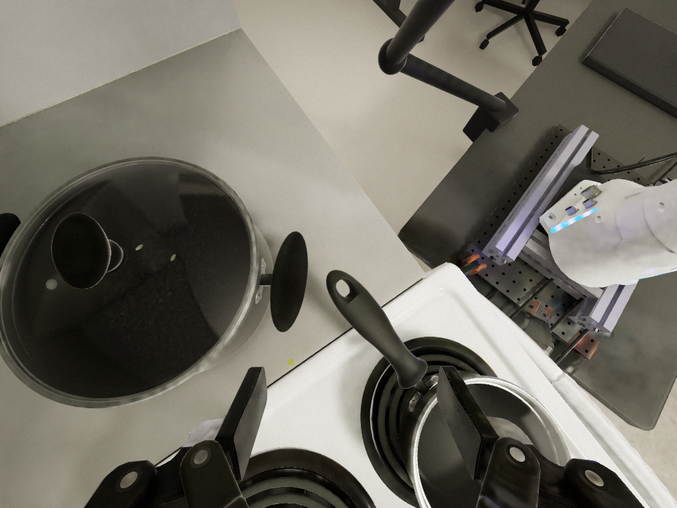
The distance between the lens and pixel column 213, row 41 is 45.0 cm.
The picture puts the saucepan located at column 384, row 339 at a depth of 23.2 cm.
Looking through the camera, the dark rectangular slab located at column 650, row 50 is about 67.5 cm away.
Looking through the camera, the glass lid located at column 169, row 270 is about 20.9 cm away.
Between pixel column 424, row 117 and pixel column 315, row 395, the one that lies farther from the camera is pixel column 424, row 117.
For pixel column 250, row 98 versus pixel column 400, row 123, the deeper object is pixel column 400, row 123.
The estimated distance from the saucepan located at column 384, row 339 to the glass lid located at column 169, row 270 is 19.8 cm.
